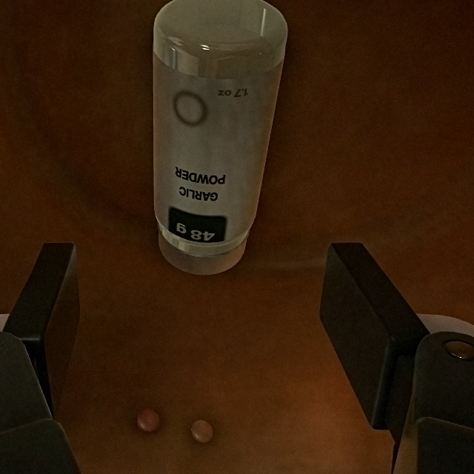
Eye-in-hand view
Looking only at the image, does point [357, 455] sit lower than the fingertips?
yes
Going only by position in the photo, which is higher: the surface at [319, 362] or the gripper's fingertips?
the gripper's fingertips
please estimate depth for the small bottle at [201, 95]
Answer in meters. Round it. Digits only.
0.17
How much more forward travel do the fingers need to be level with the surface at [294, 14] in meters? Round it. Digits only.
0.09
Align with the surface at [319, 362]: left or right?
right
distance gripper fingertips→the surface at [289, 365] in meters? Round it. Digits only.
0.13
